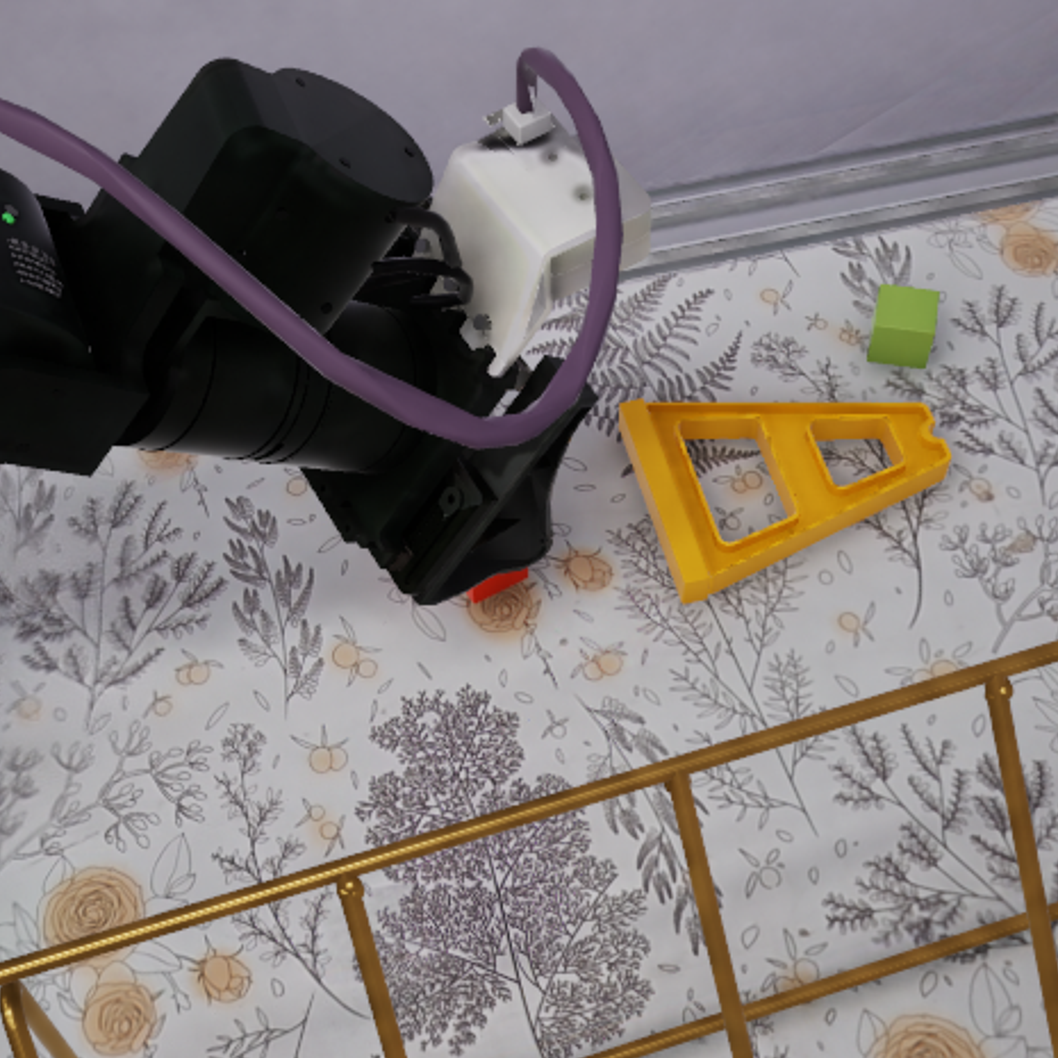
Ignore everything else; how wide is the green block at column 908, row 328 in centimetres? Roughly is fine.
3cm.

